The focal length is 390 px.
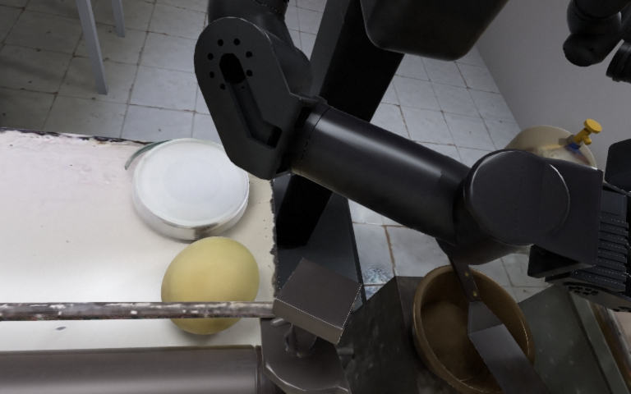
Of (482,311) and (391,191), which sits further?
(482,311)

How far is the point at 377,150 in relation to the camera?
34.6cm

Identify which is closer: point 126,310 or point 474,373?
point 126,310

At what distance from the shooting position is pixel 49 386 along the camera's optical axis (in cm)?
28.6

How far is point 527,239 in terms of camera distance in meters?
0.281

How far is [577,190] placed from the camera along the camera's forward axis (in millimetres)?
292

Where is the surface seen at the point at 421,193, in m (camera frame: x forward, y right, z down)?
(0.336, 0.091, -0.003)

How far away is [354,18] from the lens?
660mm

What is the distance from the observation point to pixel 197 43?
33.5 cm

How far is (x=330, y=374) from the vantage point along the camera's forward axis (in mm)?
306

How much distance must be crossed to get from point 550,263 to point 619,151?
7.14 inches

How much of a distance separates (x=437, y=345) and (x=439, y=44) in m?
0.449

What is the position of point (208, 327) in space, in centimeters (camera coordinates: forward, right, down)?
(45.2, -12.5, 15.3)

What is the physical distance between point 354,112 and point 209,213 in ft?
1.603

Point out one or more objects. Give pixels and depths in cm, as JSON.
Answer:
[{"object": "metal spatula", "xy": [509, 357], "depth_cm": 53.0}]

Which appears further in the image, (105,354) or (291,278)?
(105,354)

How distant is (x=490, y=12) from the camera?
20.97 inches

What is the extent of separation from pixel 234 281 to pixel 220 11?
0.287 m
